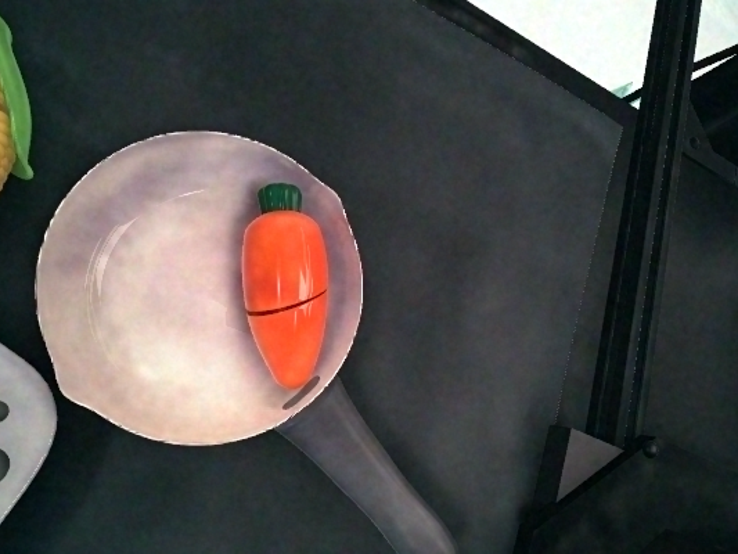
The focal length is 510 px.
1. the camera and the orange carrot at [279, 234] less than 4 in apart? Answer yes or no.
no
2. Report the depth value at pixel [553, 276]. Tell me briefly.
Around 11.5 in.
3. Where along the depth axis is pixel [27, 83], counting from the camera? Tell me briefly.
7.8 in from the camera.
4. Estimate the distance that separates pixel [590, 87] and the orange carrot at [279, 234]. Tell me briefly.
About 9.6 in apart.
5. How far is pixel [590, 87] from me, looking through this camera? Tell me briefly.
Looks like 13.0 in.
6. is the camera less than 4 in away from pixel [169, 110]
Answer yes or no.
no
